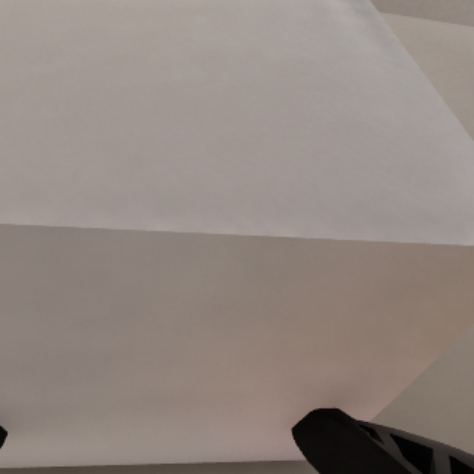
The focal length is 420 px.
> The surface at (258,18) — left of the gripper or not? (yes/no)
no
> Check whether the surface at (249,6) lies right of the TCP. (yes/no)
yes
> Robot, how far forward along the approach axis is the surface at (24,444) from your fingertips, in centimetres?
approximately 1.0 cm
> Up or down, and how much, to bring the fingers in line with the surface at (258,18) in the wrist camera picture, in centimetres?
up: 11.1 cm
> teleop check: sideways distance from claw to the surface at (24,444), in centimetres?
left: 3.9 cm
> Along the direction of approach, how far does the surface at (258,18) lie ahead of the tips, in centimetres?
approximately 0.9 cm
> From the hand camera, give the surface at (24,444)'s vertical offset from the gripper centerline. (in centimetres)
down: 0.9 cm
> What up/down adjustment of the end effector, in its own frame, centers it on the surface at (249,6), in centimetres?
up: 11.6 cm
